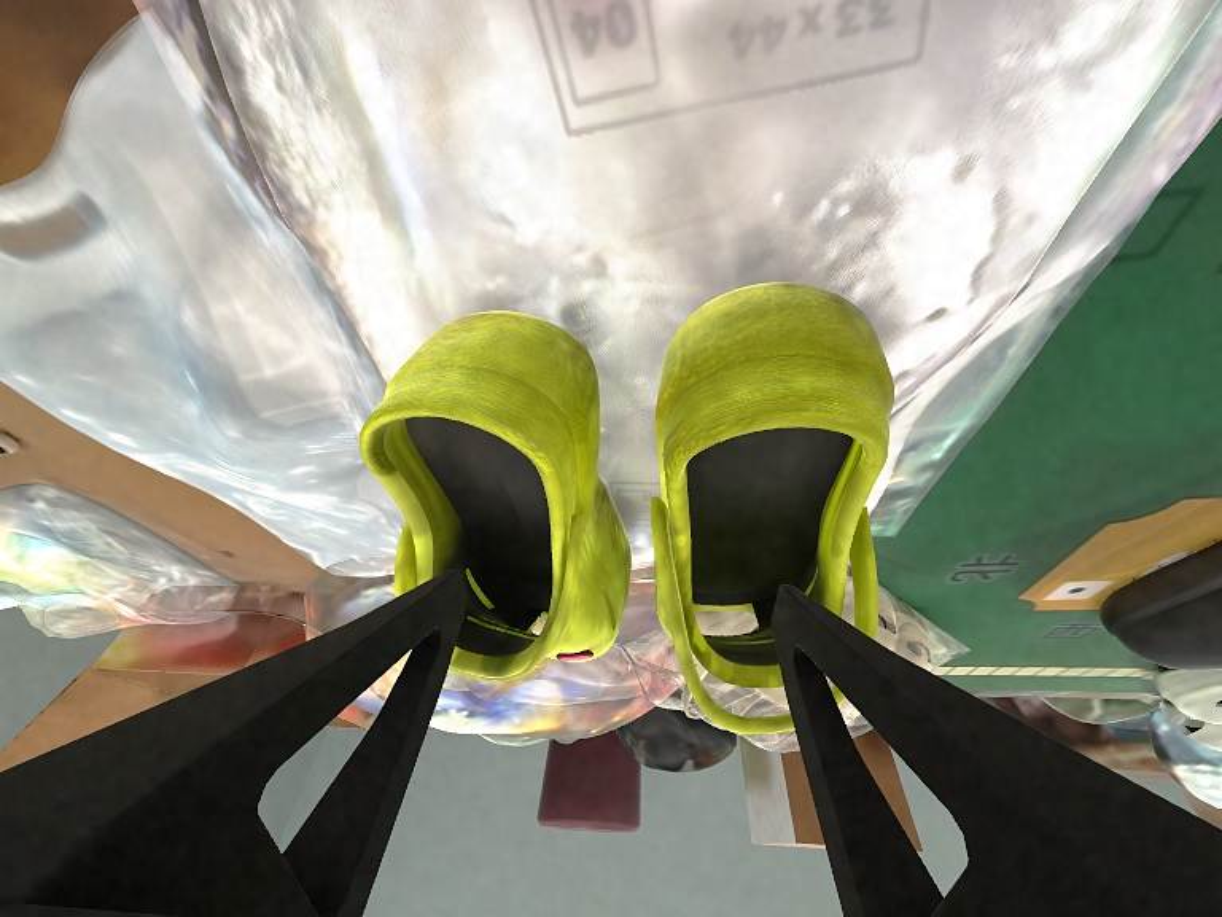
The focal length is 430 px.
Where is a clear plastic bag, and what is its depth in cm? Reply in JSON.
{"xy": [214, 354], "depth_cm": 24.0}
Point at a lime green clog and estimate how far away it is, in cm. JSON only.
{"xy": [734, 422], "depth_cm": 13.5}
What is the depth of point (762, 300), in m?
0.16
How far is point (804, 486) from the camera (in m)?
0.21
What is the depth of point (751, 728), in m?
0.17
